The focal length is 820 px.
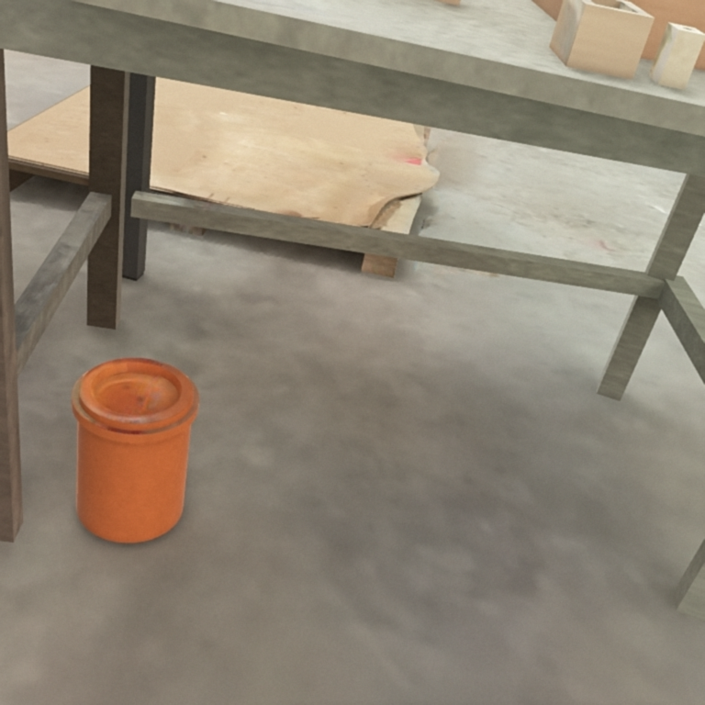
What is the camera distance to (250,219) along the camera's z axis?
146.8 cm

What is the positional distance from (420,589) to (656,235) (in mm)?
1788

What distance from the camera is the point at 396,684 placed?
1.048m

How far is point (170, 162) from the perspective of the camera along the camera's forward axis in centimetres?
209.1

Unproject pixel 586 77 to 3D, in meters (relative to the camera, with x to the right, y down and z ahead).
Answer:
(0.183, -0.215, 0.644)

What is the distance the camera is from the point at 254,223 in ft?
4.830

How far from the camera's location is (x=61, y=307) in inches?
63.91

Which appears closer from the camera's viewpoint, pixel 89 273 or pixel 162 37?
pixel 162 37

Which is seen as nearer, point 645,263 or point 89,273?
point 89,273

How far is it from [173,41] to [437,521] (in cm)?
83.2

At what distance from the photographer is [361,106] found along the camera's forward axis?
82.1cm

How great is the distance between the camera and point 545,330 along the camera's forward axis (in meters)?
1.918

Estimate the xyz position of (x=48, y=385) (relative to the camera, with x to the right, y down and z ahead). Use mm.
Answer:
(-524, 56, 1417)

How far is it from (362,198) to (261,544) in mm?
1157

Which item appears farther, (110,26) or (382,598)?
(382,598)

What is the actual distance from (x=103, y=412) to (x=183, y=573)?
0.258m

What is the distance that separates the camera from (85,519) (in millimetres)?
1151

